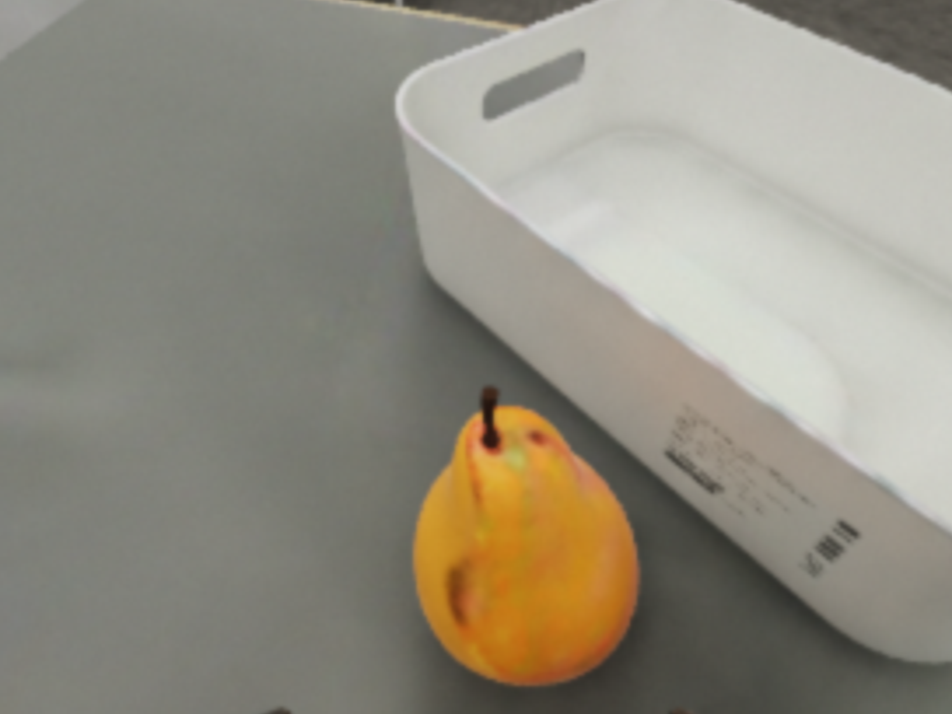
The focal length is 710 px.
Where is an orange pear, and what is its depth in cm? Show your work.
Location: (491, 579)
Opposite edges: (427, 499), (633, 608)
Apparent size = √((633 - 427)² + (608 - 499)²) = 233 px
Real size ≈ 6.8 cm
Distance from the camera = focal length × real size / apparent size = 710 × 6.8 / 233 = 20.7 cm
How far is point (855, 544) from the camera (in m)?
0.204
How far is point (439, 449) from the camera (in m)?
0.286
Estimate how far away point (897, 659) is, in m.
0.237
